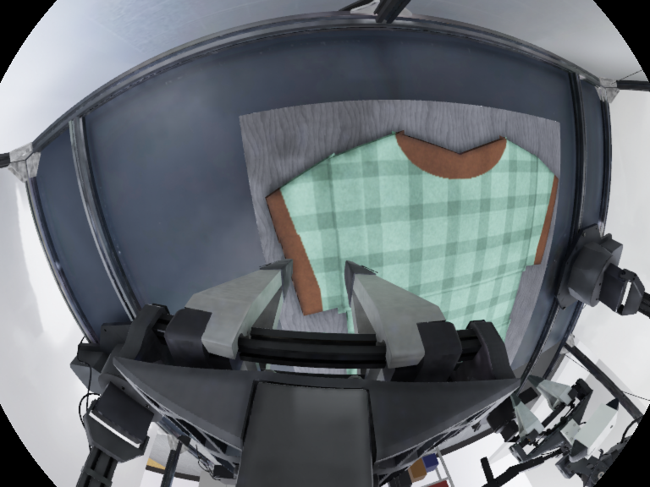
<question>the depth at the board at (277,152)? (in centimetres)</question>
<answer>I'd estimate 18.8 cm.</answer>
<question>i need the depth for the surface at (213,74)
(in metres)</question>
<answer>Depth: 0.223 m.</answer>
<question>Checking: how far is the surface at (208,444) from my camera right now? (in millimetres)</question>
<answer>The surface at (208,444) sits about 51 mm away.</answer>
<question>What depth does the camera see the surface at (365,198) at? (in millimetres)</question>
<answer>203 mm from the camera.</answer>
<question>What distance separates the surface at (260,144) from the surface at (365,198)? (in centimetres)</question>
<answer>It comes to 9.6 cm.</answer>
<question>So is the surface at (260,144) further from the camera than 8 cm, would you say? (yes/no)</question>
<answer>yes</answer>
